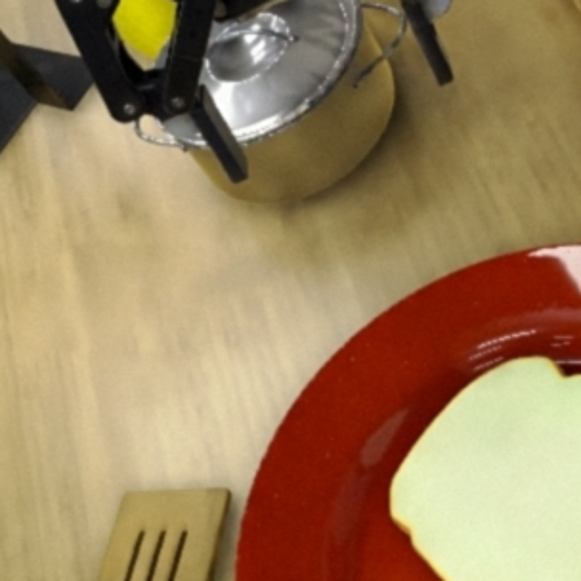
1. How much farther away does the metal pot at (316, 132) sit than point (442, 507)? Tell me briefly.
The metal pot at (316, 132) sits 136 mm further back.
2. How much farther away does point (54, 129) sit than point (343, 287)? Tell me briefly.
Point (54, 129) sits 177 mm further back.
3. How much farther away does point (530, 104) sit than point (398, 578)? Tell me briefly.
Point (530, 104) sits 125 mm further back.
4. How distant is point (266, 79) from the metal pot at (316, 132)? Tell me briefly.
~37 mm
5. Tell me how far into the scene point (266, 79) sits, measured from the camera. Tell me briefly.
Roughly 715 mm from the viewpoint.
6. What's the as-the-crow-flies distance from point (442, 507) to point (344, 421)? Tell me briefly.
It comes to 74 mm.
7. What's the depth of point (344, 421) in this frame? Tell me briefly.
Roughly 628 mm from the viewpoint.
